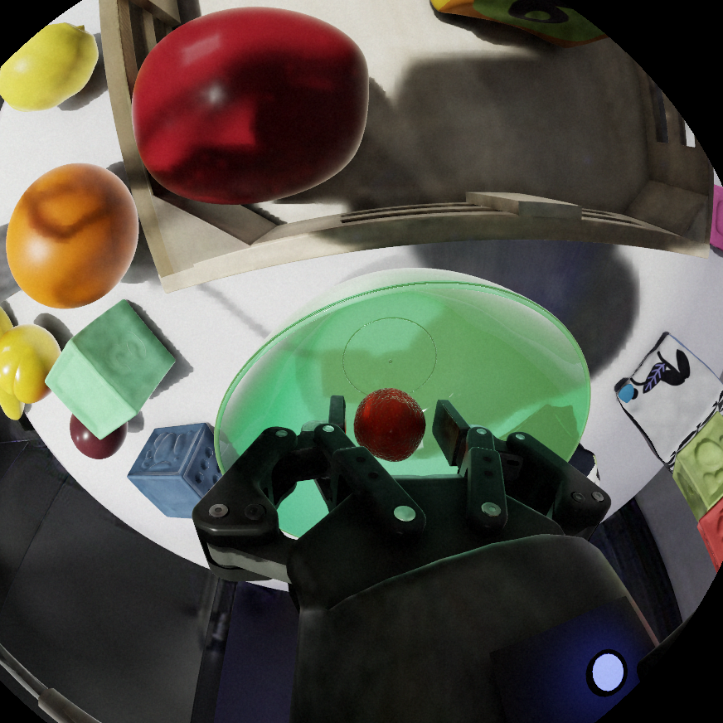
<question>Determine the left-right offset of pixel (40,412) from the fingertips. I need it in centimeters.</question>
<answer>35.4 cm to the left.</answer>
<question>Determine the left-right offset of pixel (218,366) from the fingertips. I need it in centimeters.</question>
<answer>10.4 cm to the left.</answer>
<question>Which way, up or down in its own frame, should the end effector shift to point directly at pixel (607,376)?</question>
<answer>Up.</answer>
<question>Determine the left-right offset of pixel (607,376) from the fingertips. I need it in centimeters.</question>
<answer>19.1 cm to the right.</answer>
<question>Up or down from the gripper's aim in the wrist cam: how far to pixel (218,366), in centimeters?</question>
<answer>2.0 cm up.</answer>
